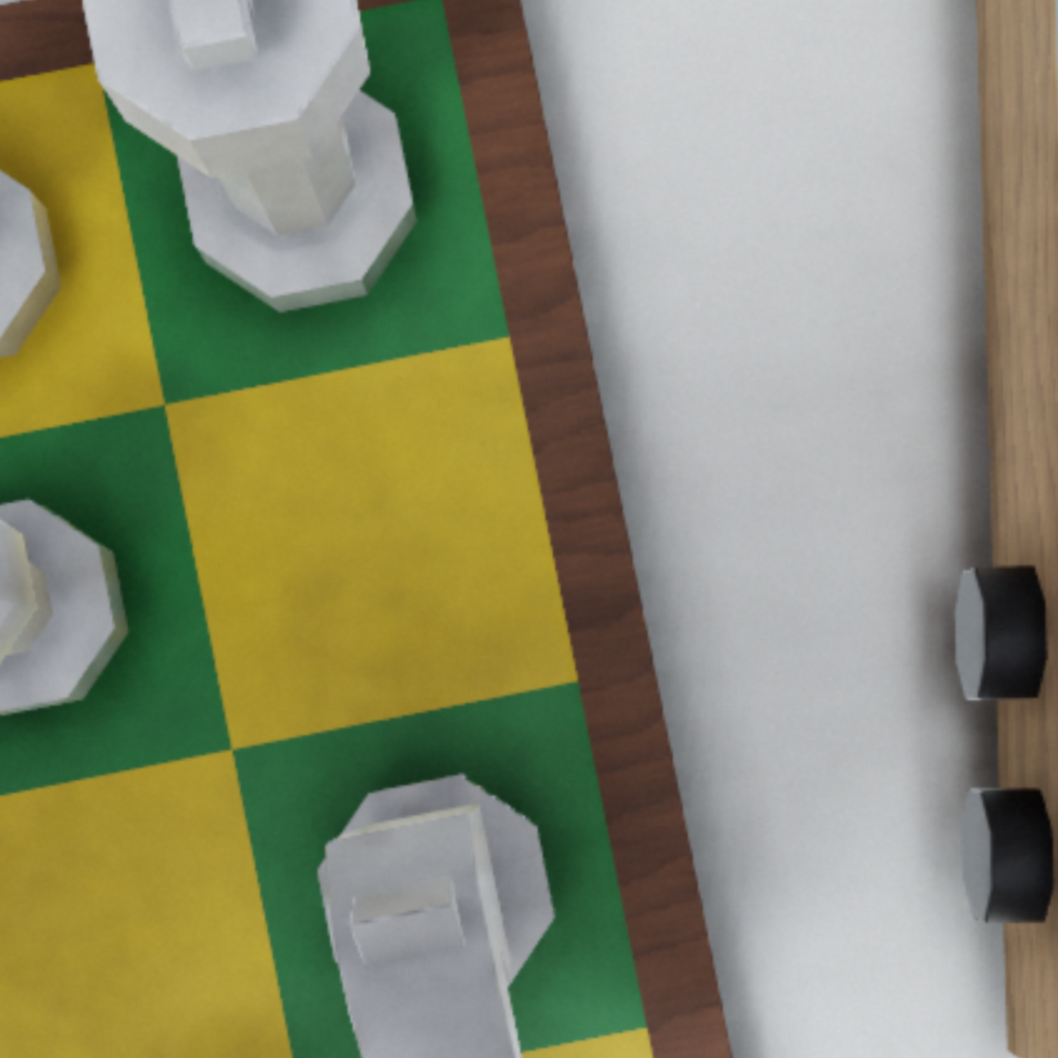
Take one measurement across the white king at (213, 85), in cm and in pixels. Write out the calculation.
True size: about 2.0 cm
Endpoints: (120, 113), (365, 42)
Apparent size = sqrt((365 - 120)^2 + (113 - 42)^2) = 255 px
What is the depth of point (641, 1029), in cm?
19.8
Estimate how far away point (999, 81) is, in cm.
20.0
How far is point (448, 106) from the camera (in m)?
0.20
